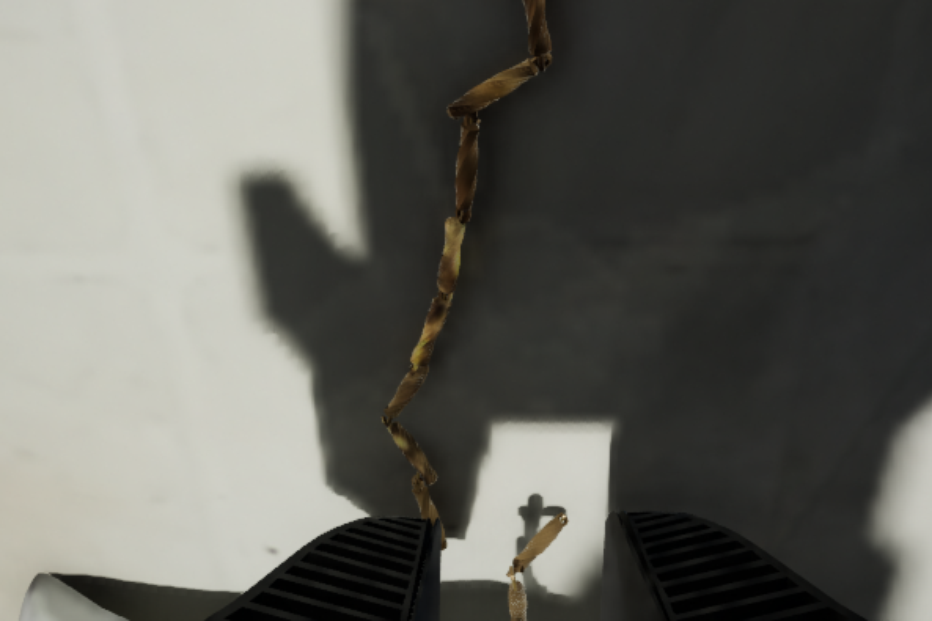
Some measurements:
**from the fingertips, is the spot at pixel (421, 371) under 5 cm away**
yep

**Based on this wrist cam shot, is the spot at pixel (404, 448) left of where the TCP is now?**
yep

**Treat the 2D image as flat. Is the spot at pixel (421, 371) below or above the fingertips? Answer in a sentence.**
In the 2D image, the spot at pixel (421, 371) is above the fingertips.

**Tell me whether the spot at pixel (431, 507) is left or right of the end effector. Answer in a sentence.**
Relative to my fingers, the spot at pixel (431, 507) is on my left.

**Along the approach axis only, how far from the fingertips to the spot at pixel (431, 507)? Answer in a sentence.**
Counting only the direction the gripper points, the spot at pixel (431, 507) is ahead of the jaw tips by 0.02 m.

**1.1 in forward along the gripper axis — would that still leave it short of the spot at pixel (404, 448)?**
nope

